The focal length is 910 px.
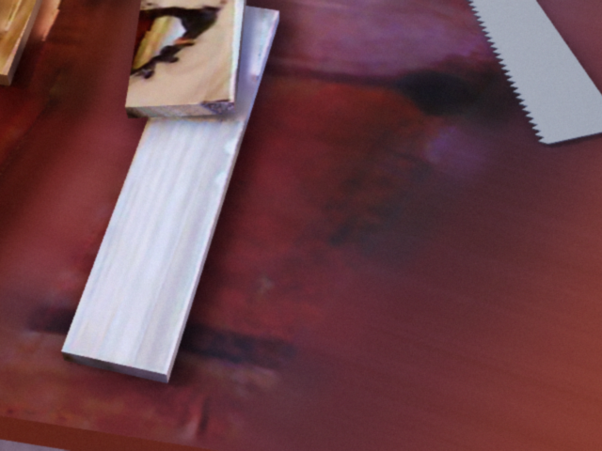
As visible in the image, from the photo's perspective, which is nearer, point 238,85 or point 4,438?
point 4,438

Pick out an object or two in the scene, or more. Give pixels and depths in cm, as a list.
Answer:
- toothed saw blade (551, 107): 44.5 cm
- pale slat (135, 253): 37.2 cm

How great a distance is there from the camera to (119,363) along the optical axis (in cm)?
34.1

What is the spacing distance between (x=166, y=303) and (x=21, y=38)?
0.17m

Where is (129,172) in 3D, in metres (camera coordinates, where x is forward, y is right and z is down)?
(0.399, -0.075, -0.023)

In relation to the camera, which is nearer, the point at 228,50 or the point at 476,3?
the point at 228,50

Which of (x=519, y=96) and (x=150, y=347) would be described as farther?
(x=519, y=96)

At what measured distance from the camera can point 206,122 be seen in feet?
1.38

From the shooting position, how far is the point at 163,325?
352 mm

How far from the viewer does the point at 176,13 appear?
45.5 centimetres

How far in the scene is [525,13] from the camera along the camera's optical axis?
1.601 ft

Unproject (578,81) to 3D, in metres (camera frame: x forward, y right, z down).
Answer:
(0.458, 0.139, -0.072)

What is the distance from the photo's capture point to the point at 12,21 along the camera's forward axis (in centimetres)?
45.4

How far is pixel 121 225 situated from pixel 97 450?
9.2 cm

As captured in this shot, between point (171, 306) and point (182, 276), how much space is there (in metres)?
0.01

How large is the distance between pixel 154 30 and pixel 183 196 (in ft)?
0.34

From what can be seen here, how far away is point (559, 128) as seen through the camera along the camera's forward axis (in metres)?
0.44

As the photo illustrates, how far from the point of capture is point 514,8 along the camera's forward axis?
1.608 ft
